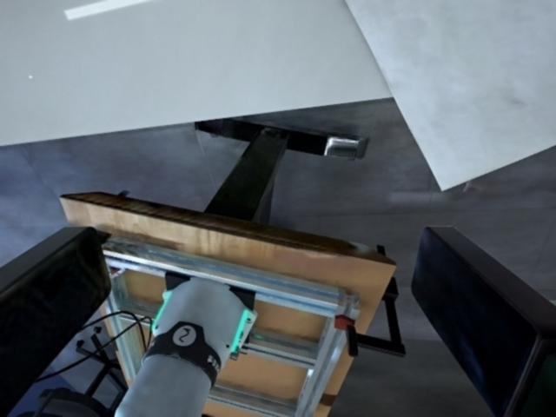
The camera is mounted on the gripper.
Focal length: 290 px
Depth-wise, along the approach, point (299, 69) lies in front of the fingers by one hundred sixty-two millimetres.
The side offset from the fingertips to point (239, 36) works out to twenty-four millimetres to the left.
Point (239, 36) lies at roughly two hundred sixteen millimetres from the camera.
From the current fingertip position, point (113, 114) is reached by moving one hundred forty-seven millimetres to the left, twenty-two millimetres up and two hundred millimetres forward.
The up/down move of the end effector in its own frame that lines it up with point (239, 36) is seventy-nine millimetres up.
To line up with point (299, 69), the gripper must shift right.
